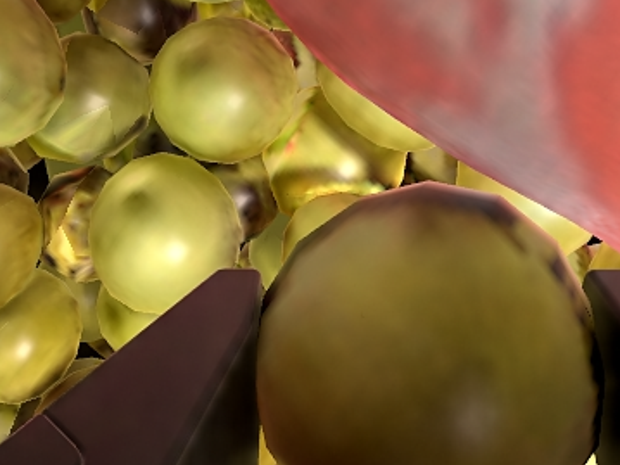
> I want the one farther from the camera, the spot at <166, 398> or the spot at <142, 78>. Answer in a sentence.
My answer is the spot at <142, 78>.
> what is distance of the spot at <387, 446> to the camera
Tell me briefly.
Roughly 9.0 centimetres.
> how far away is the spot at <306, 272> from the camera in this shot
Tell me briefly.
9.7 centimetres, roughly.
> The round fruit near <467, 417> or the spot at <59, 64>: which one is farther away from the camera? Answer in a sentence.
That would be the spot at <59, 64>.
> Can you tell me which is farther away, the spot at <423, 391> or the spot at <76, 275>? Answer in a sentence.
The spot at <76, 275> is farther.
